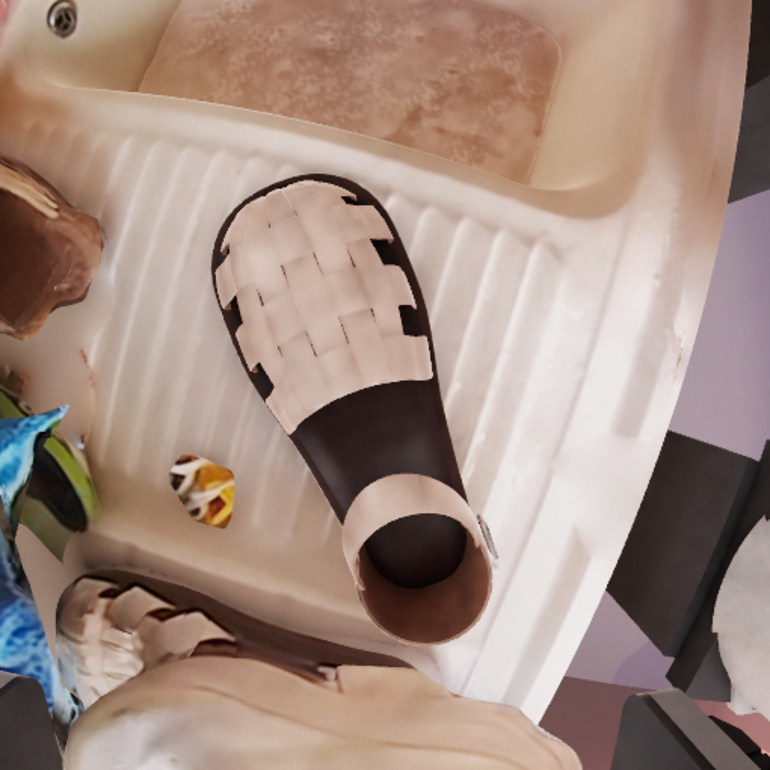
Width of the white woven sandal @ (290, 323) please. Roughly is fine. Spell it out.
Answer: Eight centimetres.
